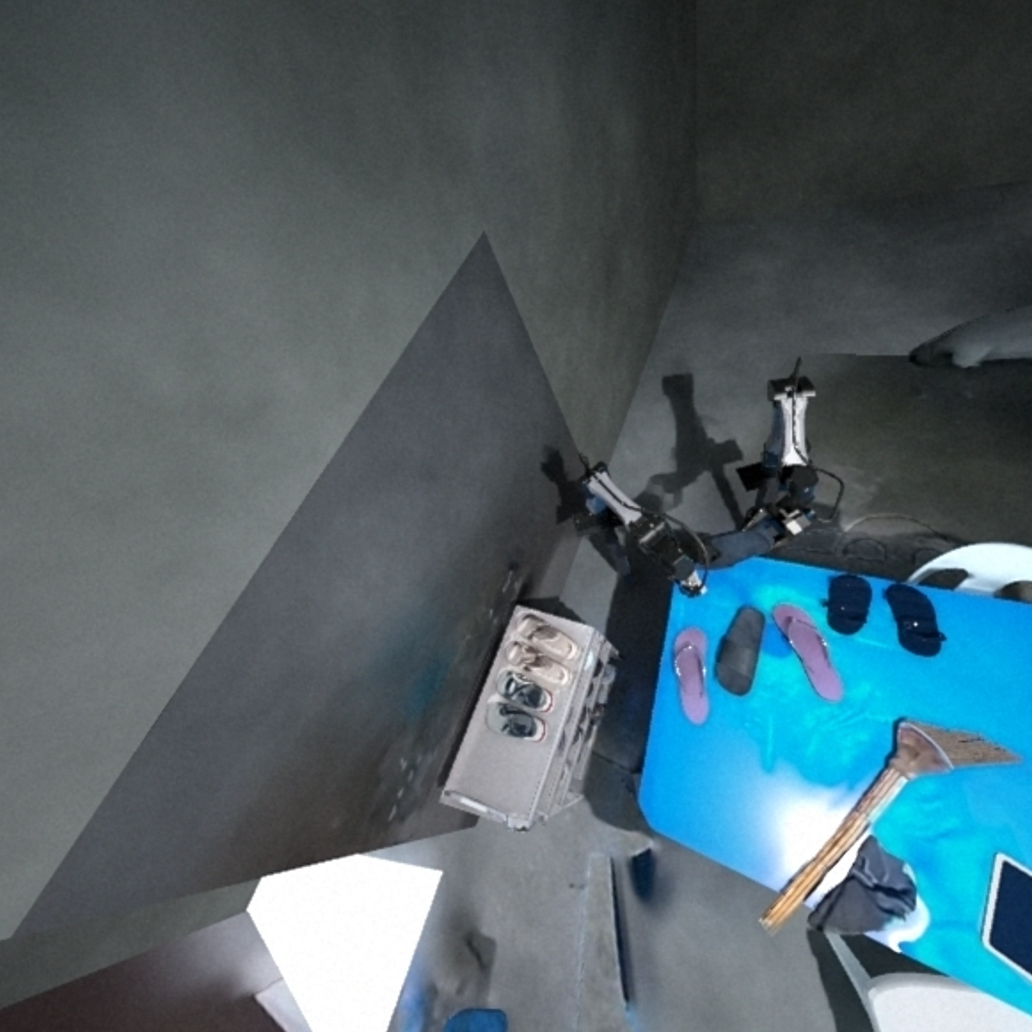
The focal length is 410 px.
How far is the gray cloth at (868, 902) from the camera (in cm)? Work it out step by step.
True span ~ 19.8 cm
Edges: (846, 934), (900, 859)
Apparent span = sqrt((900 - 846)**2 + (934 - 859)**2) = 92 px
Distance from the camera = focal length * true span / apparent span = 410 * 19.8 / 92 = 88.2 cm
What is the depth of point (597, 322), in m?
2.028
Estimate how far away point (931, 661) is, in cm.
105.8
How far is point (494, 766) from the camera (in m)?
1.333
